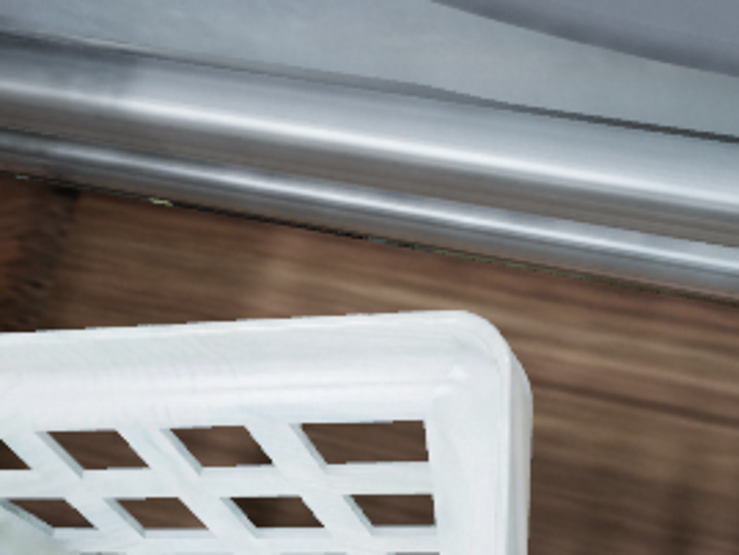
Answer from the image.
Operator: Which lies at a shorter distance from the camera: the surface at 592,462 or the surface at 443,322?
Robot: surface at 443,322
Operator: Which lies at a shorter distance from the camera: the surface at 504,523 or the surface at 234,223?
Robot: surface at 504,523
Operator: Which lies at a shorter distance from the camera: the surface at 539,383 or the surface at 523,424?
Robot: surface at 523,424
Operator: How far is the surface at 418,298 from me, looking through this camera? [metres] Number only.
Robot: 0.253
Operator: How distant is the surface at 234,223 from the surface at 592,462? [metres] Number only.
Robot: 0.078
